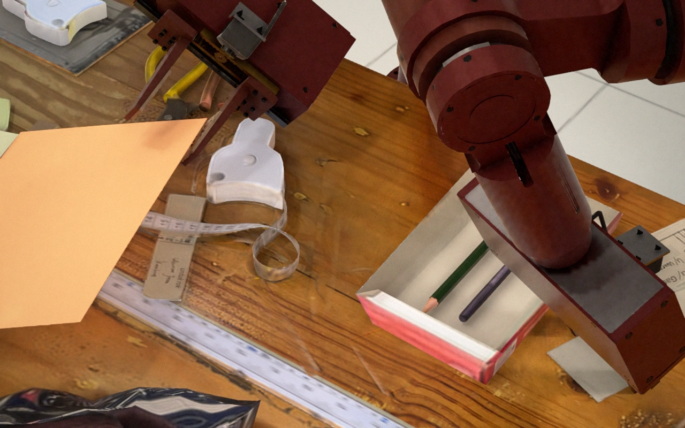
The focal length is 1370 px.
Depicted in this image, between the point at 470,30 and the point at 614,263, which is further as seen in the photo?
the point at 614,263

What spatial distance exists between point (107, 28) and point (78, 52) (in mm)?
42

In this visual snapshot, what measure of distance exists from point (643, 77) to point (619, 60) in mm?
16

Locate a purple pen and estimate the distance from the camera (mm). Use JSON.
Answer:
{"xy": [473, 306], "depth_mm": 911}

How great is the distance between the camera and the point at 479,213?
31.51 inches

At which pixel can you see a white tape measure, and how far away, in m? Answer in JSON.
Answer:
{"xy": [238, 170], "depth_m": 0.990}

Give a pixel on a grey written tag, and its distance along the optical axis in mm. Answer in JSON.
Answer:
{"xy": [180, 252], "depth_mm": 946}

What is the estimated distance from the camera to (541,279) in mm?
776

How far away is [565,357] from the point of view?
0.89 m

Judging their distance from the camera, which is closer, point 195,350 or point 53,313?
point 53,313

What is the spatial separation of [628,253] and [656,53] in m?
0.12

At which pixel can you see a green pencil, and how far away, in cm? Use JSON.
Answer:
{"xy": [457, 275], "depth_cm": 93.2}

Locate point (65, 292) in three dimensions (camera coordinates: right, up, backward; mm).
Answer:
(-169, -48, -833)

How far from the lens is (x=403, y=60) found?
0.67 metres

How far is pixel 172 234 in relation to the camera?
0.96 meters

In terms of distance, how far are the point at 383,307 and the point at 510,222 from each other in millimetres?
198

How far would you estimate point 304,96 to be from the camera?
97.2 cm

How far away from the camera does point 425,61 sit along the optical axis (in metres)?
0.66

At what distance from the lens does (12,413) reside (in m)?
0.81

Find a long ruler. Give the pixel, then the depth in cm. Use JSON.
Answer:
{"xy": [175, 327], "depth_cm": 89.2}

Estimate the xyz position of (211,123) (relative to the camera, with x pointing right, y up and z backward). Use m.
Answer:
(-0.090, 0.063, -0.944)

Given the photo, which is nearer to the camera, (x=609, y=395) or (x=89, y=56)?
(x=609, y=395)
